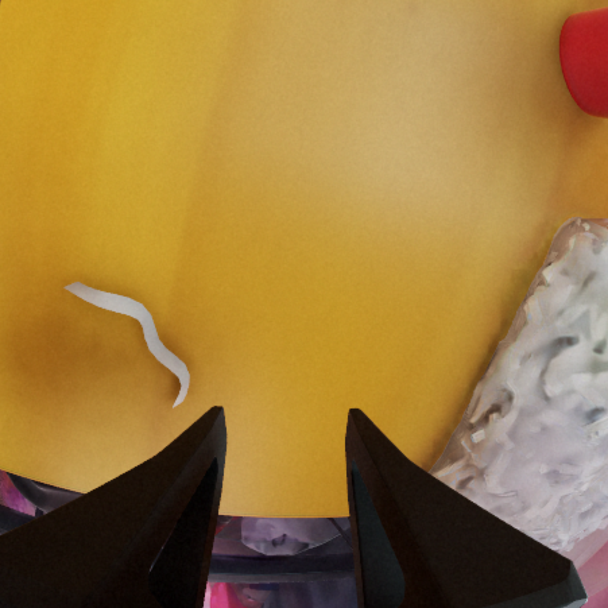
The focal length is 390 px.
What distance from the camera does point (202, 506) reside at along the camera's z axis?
8.8 cm

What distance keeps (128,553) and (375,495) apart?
4.7cm

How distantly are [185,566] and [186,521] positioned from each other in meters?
0.01

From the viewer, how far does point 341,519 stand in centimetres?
90.7

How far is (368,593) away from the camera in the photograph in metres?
0.07

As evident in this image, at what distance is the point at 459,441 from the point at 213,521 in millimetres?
215

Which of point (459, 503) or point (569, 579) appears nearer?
point (569, 579)

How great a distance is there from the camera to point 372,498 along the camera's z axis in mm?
73

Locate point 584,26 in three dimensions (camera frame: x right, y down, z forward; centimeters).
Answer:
(16.7, -15.1, 14.3)

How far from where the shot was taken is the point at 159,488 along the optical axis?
0.06 metres

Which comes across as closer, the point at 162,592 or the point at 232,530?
the point at 162,592

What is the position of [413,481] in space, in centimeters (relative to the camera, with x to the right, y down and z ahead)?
(2.0, 3.3, 6.5)

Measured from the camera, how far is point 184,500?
6.8 centimetres

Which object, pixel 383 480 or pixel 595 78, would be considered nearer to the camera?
pixel 383 480

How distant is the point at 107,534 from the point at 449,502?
0.05 metres

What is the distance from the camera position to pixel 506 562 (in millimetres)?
39

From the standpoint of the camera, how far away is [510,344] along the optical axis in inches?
8.86
